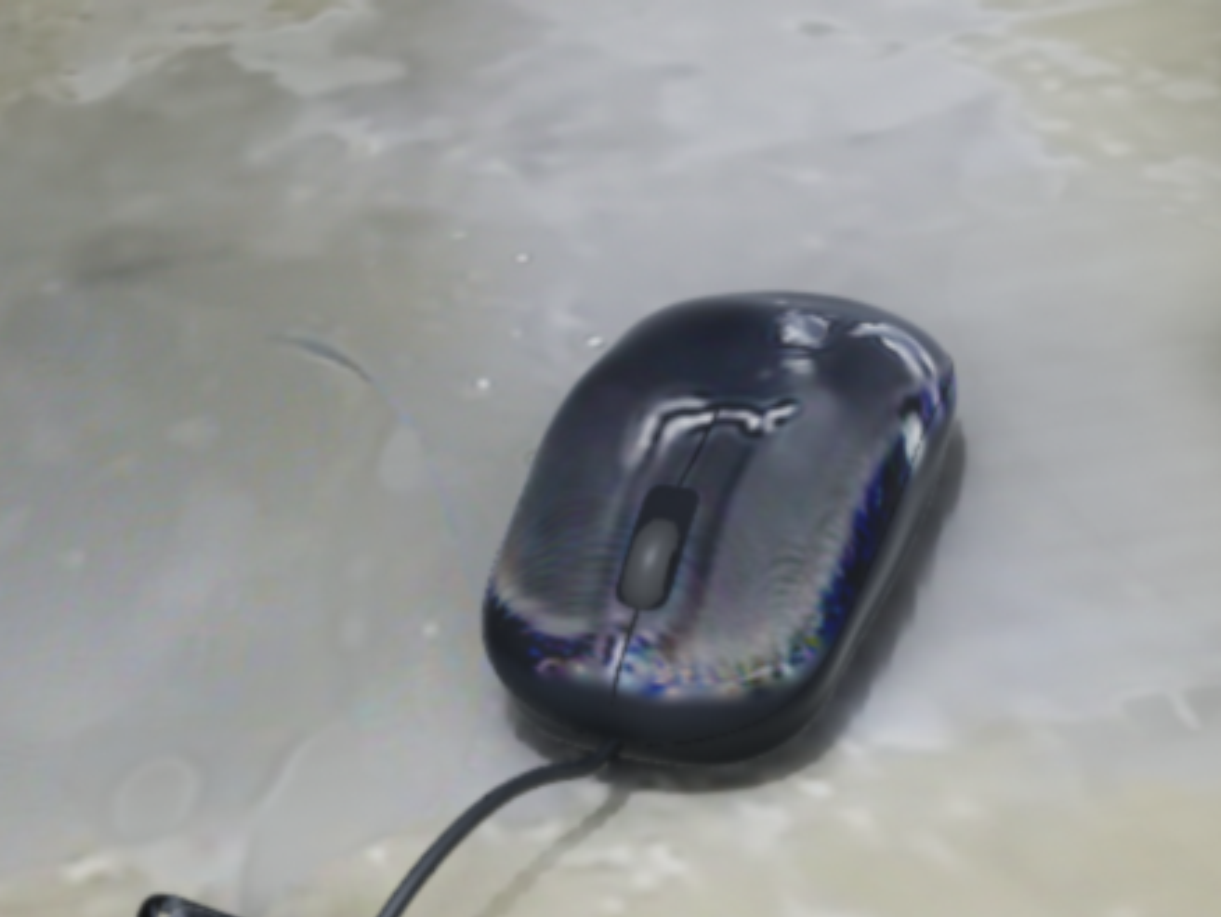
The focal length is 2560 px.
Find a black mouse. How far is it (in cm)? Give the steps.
Location: (681, 522)
Edges: (535, 450), (889, 591)
Size in pixels = sqrt((889 - 535)^2 + (591 - 450)^2) = 381 px
True size: about 5.9 cm
Distance from the camera = focal length * true size / size in pixels = 2560 * 5.9 / 381 = 39.6 cm
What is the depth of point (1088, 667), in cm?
39.8
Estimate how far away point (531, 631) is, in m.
0.384
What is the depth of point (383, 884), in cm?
37.5
